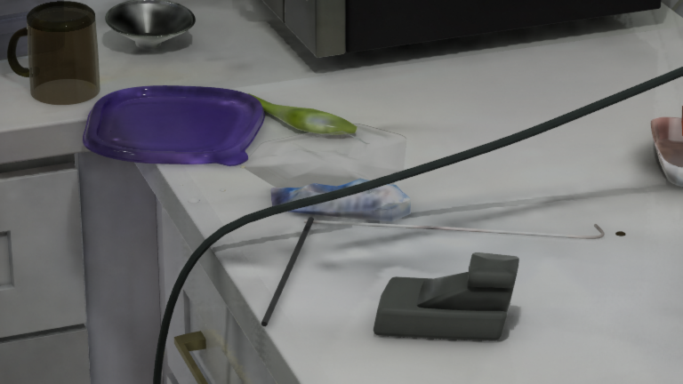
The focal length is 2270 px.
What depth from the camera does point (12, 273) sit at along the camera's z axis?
2.348 m

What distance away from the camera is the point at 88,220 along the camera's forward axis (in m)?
2.361

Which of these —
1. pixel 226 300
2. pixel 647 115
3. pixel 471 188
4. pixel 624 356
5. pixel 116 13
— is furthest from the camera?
pixel 116 13

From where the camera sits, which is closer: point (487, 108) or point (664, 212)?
point (664, 212)

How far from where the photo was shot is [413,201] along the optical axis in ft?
6.946

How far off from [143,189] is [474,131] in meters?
0.361

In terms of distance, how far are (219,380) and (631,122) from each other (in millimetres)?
495

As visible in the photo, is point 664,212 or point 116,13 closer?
point 664,212

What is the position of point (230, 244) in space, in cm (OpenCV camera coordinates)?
(-10.0, 4.7, 203.9)

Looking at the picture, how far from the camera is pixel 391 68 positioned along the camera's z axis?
7.897 ft

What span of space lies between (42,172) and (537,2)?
1.841ft

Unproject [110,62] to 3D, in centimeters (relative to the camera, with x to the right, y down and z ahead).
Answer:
(-24.7, -13.8, 242.3)

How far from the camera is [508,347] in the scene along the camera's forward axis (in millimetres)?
1870

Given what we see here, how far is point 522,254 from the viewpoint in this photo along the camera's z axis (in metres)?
2.019

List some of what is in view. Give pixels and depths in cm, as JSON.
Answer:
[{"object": "brown mug", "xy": [53, 59], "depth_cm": 229.6}, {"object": "black straw", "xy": [277, 292], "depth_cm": 194.4}, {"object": "dark grey block", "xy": [419, 304], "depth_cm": 187.8}, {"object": "purple lid", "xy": [174, 129], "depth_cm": 225.5}, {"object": "green spoon", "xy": [298, 116], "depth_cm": 224.9}, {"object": "shiny metal container", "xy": [138, 20], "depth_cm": 247.1}]

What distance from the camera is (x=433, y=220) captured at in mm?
2082

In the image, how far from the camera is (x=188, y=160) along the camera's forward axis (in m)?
2.190

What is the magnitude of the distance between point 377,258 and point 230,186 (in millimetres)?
202
